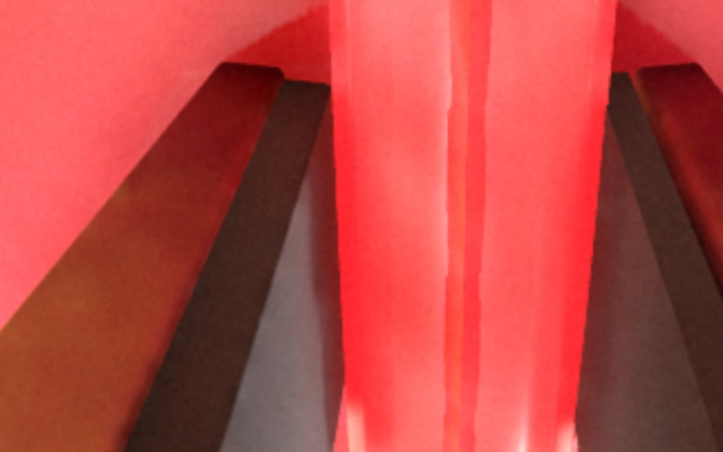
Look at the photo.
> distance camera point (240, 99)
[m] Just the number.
0.06
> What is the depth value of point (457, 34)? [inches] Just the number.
2
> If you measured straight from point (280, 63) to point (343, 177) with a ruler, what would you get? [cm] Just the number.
1
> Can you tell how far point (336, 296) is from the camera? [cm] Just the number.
7
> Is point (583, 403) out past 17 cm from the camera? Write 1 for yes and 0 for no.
0
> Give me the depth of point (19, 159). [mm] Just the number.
79
